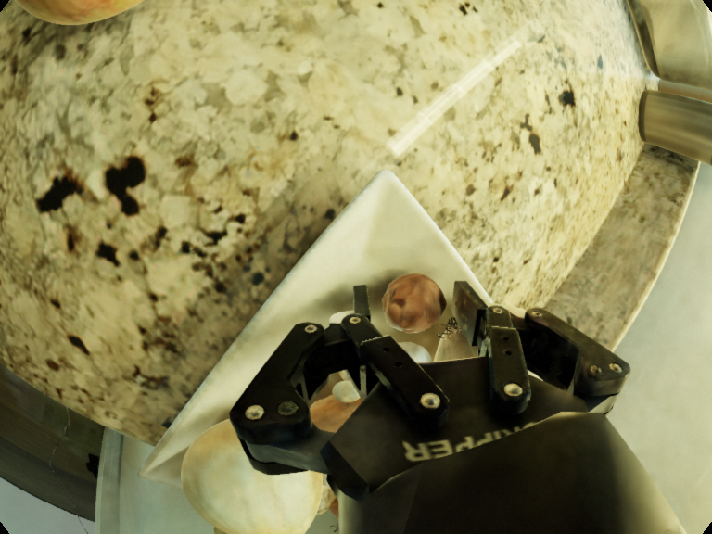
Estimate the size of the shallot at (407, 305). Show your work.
Real size ~ 3.4 cm
Edges: (385, 316), (440, 289)
Size in the image = sqrt((440 - 385)**2 + (316 - 289)**2) = 61 px
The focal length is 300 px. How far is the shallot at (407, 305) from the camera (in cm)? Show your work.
Depth = focal length * real size / size in the image = 300 * 3.4 / 61 = 16.7 cm
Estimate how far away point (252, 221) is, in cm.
14.1
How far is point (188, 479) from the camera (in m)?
0.12
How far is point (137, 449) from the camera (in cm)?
85.2
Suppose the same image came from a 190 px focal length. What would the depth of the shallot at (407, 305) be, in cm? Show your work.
Depth = focal length * real size / size in the image = 190 * 3.4 / 61 = 10.6 cm
